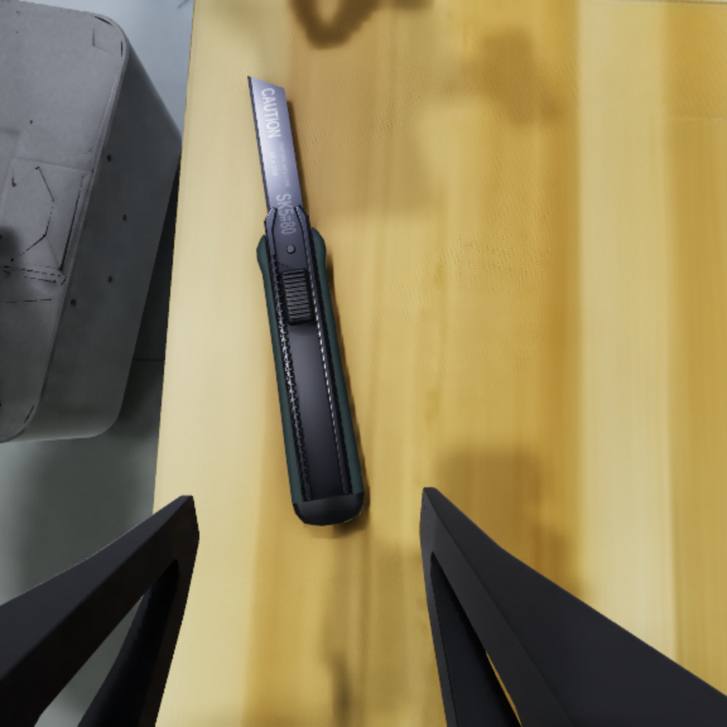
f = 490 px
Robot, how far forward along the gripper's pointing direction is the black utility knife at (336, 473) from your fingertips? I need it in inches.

About 3.8 in.

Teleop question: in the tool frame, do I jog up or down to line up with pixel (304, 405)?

Down.

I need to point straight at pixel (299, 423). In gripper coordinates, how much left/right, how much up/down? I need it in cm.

Left by 1.2 cm / down by 4.1 cm.

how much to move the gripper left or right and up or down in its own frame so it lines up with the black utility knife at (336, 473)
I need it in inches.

Right by 0.2 in / down by 2.5 in.

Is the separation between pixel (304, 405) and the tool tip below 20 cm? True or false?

True.

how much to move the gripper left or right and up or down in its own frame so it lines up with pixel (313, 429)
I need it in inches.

Left by 0.2 in / down by 1.8 in.

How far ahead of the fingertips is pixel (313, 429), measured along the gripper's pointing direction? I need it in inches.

About 4.2 in.

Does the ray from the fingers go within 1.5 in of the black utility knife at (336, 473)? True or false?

False.

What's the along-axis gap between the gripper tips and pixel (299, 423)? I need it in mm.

About 105 mm.

